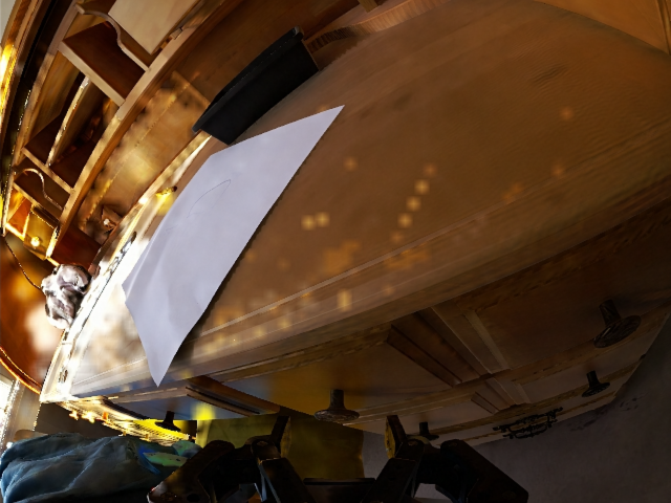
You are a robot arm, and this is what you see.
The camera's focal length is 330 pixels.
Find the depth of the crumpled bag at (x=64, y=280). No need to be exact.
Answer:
61 cm
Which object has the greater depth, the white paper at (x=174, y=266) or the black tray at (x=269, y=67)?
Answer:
the black tray
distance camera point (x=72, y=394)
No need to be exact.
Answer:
32 cm
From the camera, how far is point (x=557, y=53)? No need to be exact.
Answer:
11 cm
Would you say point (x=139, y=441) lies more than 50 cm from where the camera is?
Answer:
no
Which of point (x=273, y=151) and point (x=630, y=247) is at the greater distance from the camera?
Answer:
point (x=273, y=151)
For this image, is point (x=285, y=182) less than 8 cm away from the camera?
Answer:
no
